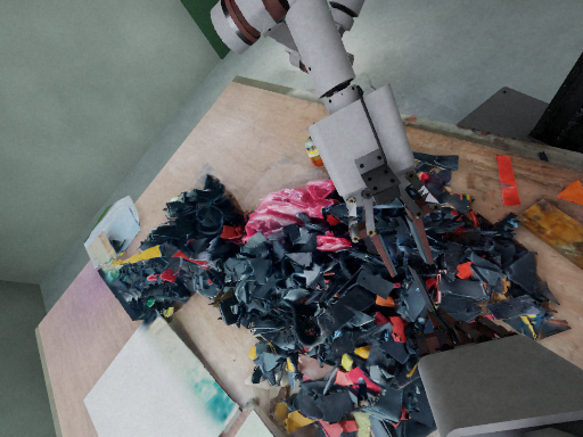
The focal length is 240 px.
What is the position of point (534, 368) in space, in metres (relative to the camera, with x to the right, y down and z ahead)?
(0.142, 0.087, 0.142)

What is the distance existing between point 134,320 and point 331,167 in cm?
77.5

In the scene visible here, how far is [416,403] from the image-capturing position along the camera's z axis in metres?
0.386

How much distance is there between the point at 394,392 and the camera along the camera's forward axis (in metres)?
0.401

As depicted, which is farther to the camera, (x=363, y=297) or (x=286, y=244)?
(x=286, y=244)

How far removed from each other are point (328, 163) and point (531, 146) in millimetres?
519

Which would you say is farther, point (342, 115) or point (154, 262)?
point (154, 262)

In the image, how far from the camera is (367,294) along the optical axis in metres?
0.454

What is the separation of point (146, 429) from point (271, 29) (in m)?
0.804

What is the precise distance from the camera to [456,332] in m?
0.242

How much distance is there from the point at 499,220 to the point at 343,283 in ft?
1.022

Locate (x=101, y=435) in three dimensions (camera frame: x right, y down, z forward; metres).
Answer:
(-0.465, 0.532, 0.597)

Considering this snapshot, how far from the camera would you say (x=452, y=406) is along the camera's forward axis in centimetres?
13.6

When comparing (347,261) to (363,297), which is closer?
(363,297)

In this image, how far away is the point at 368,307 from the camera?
443 mm

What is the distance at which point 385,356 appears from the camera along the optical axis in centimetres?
41.7

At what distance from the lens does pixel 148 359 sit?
0.626 metres
